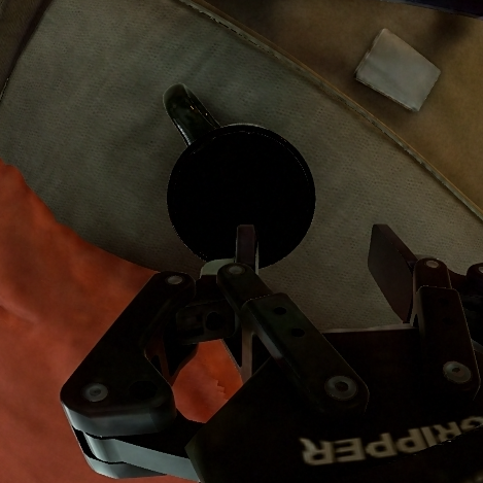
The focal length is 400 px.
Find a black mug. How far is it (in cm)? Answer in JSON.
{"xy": [214, 176], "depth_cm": 30.3}
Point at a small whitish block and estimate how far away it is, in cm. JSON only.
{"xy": [413, 84], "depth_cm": 65.3}
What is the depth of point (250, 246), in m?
0.142
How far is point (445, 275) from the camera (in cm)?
11.5
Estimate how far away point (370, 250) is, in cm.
16.9
